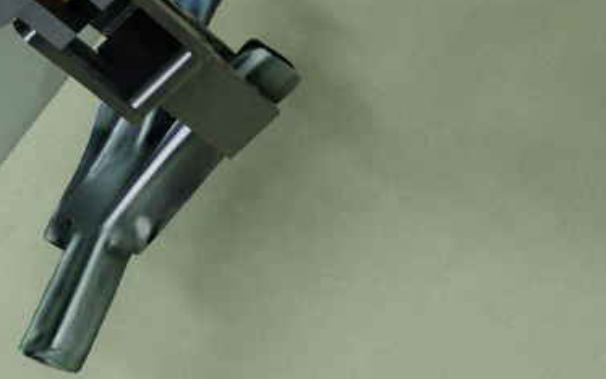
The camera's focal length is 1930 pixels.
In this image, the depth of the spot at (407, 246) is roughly 0.65 m.
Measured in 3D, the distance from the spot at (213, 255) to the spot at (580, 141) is 0.14 m.
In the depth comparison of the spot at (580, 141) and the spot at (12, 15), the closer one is the spot at (12, 15).
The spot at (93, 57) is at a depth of 0.59 m.
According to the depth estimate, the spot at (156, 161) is 0.65 m from the camera.
